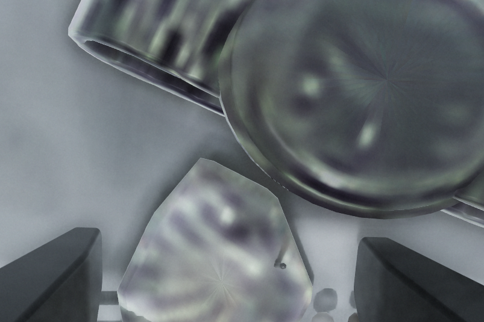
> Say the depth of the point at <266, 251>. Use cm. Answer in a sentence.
Looking through the camera, the point at <266, 251> is about 11.7 centimetres away.
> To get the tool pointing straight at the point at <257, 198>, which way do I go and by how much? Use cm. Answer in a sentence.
The lateral and vertical move bringing the gripper in line with the point at <257, 198> is 0.5 centimetres to the right and 0.8 centimetres up.
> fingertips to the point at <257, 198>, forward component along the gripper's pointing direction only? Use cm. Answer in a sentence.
The approach-axis offset between the TCP and the point at <257, 198> is 0.8 centimetres.
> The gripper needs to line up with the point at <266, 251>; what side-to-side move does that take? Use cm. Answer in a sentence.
The left-right offset of the point at <266, 251> with respect to the end effector is 0.7 centimetres to the right.
